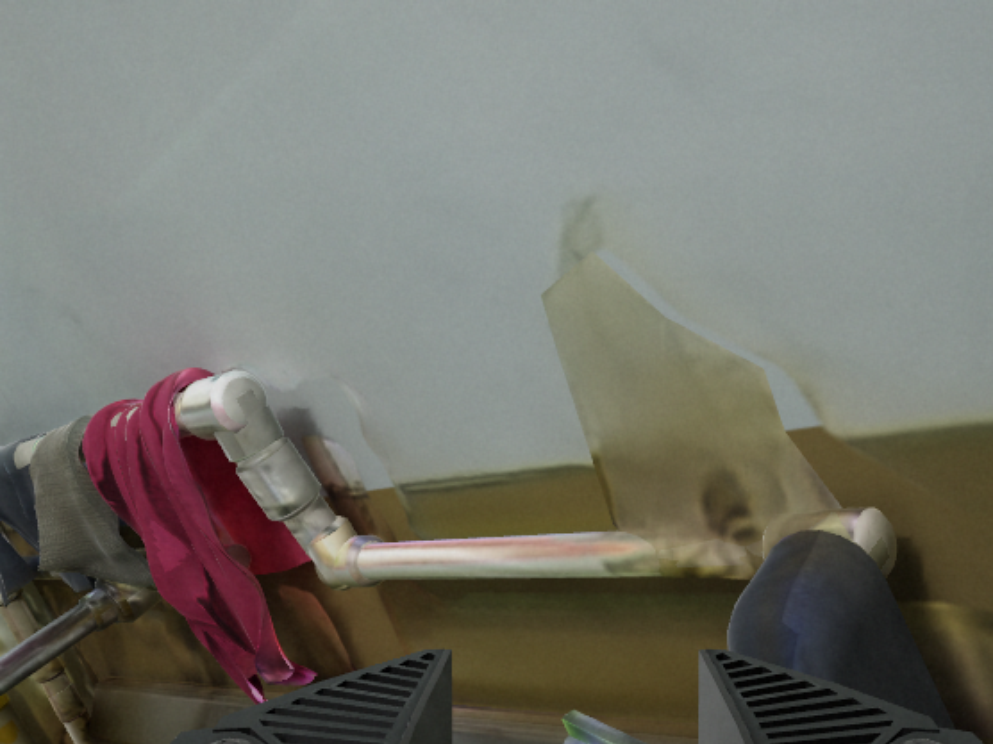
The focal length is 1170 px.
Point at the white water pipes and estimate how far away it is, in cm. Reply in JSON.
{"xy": [317, 527], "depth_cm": 61.9}
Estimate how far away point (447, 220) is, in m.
0.506
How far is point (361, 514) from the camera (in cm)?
66.1
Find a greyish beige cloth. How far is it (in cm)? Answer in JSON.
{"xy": [72, 537], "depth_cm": 76.9}
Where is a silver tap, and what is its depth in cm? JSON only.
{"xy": [22, 668], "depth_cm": 73.8}
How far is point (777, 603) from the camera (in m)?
0.373
